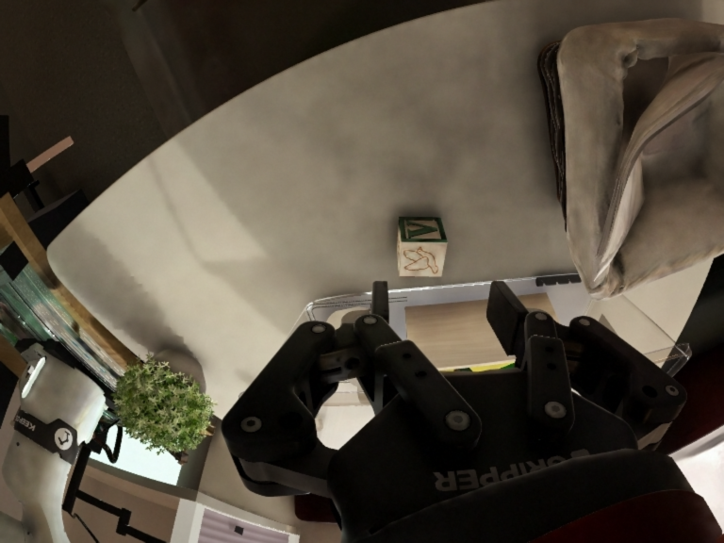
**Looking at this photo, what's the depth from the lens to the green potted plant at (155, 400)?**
278 millimeters

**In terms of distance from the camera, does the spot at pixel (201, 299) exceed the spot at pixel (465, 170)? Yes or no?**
yes

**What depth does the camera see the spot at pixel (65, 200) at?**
831 millimeters

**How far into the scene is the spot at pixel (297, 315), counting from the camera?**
302 millimeters

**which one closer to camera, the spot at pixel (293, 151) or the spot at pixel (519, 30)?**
the spot at pixel (519, 30)

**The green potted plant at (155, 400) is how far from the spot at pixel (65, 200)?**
1086 millimeters

